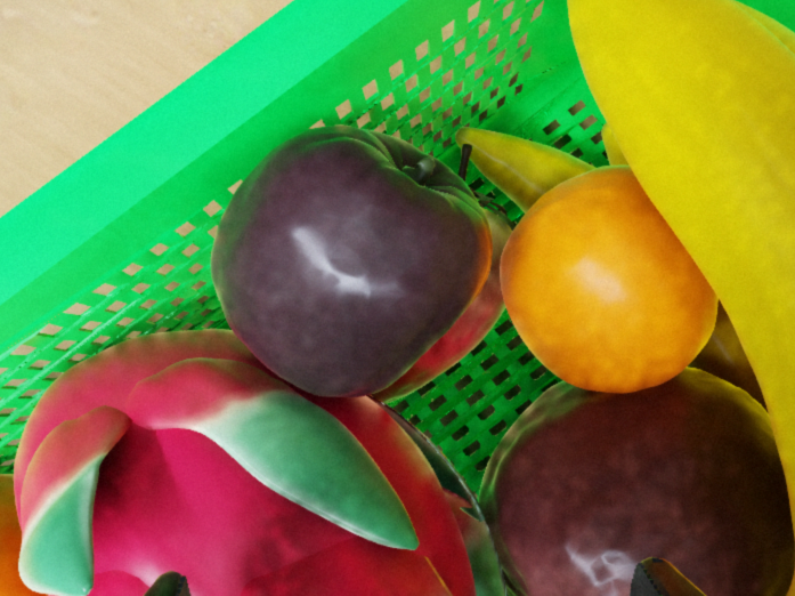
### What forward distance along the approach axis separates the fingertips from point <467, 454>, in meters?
0.101 m

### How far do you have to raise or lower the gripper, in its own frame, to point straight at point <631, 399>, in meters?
down 0.012 m

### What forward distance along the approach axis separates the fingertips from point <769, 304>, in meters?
0.022 m

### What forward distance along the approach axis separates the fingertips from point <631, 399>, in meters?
0.060 m

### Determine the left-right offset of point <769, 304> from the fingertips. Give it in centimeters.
right 6.2 cm

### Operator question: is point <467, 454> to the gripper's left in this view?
no

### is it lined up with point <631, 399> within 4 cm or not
no

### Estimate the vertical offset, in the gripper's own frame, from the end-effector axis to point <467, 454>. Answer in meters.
down 0.069 m

